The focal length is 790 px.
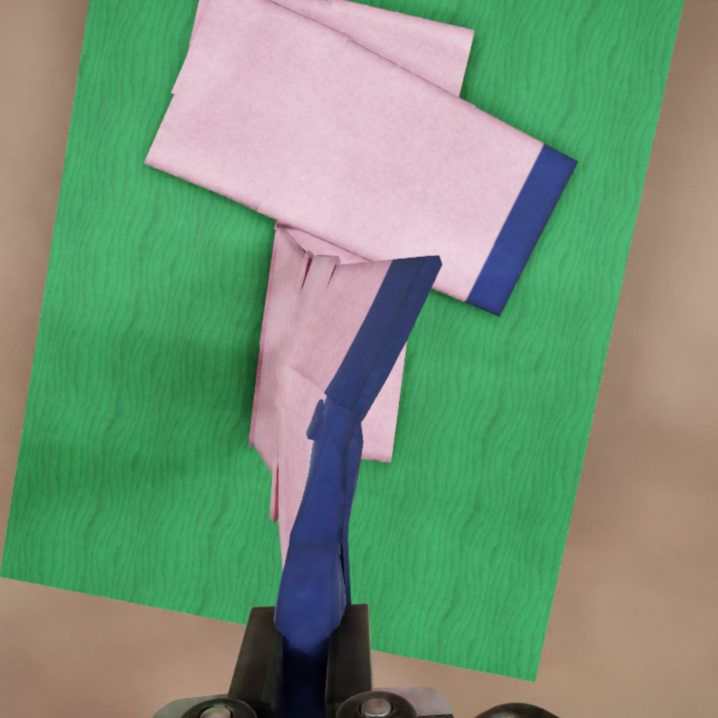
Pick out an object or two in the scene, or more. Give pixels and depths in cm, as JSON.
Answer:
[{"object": "jogging trousers", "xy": [303, 136], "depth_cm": 48.0}]

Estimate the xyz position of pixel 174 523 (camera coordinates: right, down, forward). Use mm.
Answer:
(-120, 107, 515)

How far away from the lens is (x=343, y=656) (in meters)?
0.134

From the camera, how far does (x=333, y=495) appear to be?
0.159m

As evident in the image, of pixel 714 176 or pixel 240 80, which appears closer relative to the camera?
pixel 240 80

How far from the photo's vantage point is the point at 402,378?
0.503 m

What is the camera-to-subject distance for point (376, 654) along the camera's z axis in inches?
23.49

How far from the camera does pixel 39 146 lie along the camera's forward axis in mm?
577

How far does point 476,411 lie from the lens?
0.504m

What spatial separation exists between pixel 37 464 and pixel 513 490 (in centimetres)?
31.0

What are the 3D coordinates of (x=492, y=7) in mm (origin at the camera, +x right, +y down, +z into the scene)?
(82, -216, 484)

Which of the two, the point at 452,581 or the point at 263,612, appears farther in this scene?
the point at 452,581

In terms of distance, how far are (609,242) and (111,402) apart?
1.092 feet

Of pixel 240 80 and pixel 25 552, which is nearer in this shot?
pixel 240 80

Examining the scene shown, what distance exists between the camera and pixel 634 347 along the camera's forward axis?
57.6 cm

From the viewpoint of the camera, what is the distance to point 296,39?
47.7 cm

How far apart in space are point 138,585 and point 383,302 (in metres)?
0.400

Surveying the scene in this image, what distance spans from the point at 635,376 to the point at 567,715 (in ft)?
0.863
